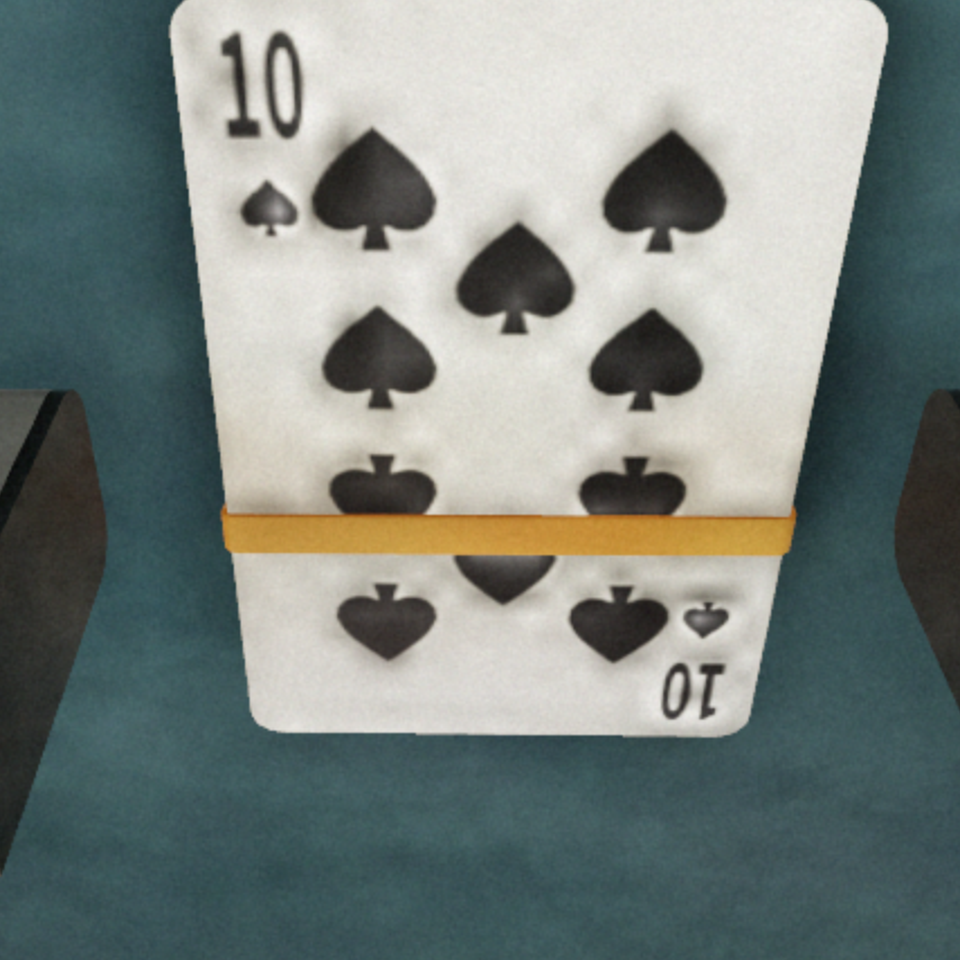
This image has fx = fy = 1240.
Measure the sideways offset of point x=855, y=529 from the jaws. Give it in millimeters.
For point x=855, y=529: 44 millimeters to the right.
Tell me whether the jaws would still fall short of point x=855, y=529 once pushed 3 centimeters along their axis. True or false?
False
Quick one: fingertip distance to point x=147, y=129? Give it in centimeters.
Close to 4.7 centimeters.
